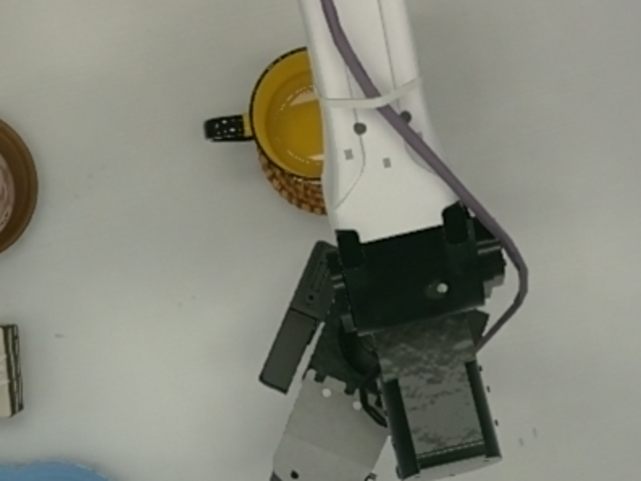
Prompt: Estimate the real-world distance between point x=67, y=91 and point x=210, y=472.
Response: Around 29.7 cm.

Prompt: what's the real distance point x=436, y=0 to point x=491, y=271
Response: Around 36.7 cm.

Prompt: Quick one: depth of point x=554, y=171?
Response: Around 99.1 cm.

Prompt: How far is point x=112, y=386 away from point x=554, y=171?
Response: Around 35.9 cm.

Prompt: Can you tell how far point x=622, y=418 is from the camera?
Response: Around 99.0 cm.

Prompt: From where this photo was taken, how far away is point x=112, y=386?
Response: Around 99.6 cm.

Prompt: Is point x=210, y=472 nearer the camera than point x=491, y=271, or is it the reverse?
Response: Point x=491, y=271.

Prompt: please estimate depth for point x=436, y=0
Response: Around 99.3 cm.

